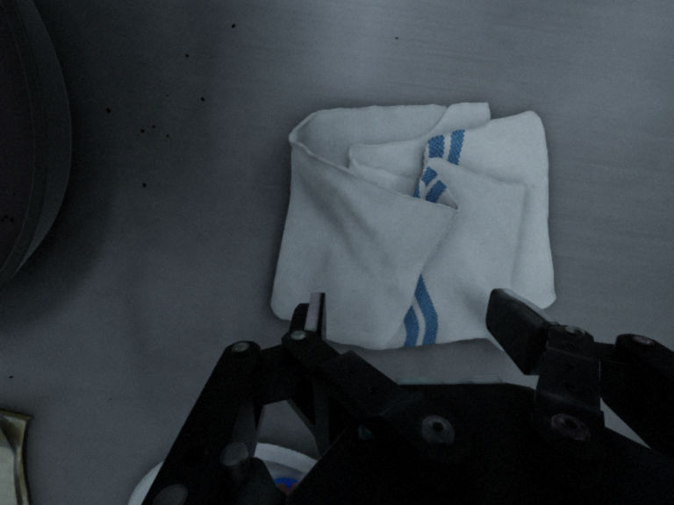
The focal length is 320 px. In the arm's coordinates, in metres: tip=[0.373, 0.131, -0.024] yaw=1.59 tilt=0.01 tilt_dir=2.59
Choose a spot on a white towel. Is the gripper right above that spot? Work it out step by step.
White towel: at (429, 202)
Going straight down, the gripper lands at: (387, 269)
Offset right in the image ≈ 0.022 m
Offset up in the image ≈ 0.046 m
Image right, in the arm's axes = (cos(yaw), sin(yaw)) = (cos(1.59), sin(1.59)) = (-0.019, 1.000)
Image up, in the arm's axes = (-sin(yaw), cos(yaw)) = (-1.000, -0.019)
Move = offset right * image right + offset up * image up = 0.022 * (-0.019, 1.000) + 0.046 * (-1.000, -0.019) = (-0.046, 0.021) m
Target = tip + move = (0.373, 0.131) + (-0.046, 0.021) = (0.327, 0.152) m
Distance to move = sqrt((-0.046)^2 + 0.021^2) = 0.051 m
Lined up (within 0.02 m)? 0.051 >= 0.02, so no
